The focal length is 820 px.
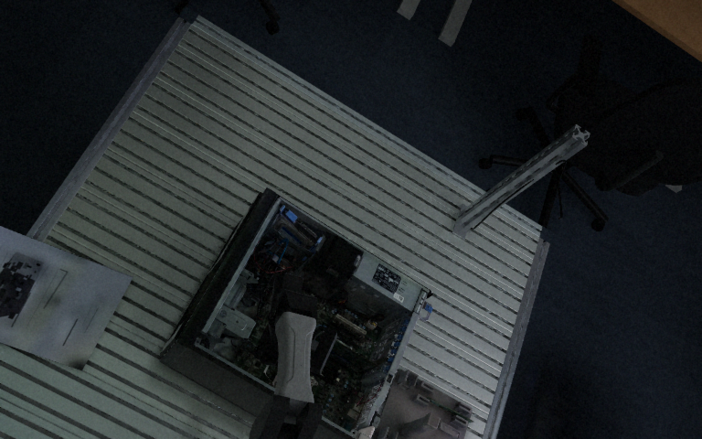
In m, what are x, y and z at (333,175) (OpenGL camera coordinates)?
(-0.047, 0.116, -2.151)

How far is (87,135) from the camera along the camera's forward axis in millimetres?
2801

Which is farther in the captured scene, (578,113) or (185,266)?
(578,113)

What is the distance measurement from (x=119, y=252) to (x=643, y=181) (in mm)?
2103

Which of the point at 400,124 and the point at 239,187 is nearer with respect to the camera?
the point at 239,187

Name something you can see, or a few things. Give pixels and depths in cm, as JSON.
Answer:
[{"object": "white printed paper sheets", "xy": [55, 305], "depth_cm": 172.3}]

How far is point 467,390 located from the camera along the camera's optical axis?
6.733 feet

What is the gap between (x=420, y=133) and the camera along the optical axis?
11.169ft

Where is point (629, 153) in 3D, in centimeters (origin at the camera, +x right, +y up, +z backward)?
(99.2, 23.6, -291.8)

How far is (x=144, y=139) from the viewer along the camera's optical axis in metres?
1.96

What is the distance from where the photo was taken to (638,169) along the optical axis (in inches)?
113.33

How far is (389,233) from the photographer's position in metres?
2.14

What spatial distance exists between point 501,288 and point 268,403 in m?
1.00

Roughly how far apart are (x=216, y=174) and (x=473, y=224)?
0.70 m

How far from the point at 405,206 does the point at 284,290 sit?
2.382ft

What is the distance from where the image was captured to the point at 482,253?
2.24 meters

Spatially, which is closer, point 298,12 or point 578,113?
point 578,113

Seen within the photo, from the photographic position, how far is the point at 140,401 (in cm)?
172.2
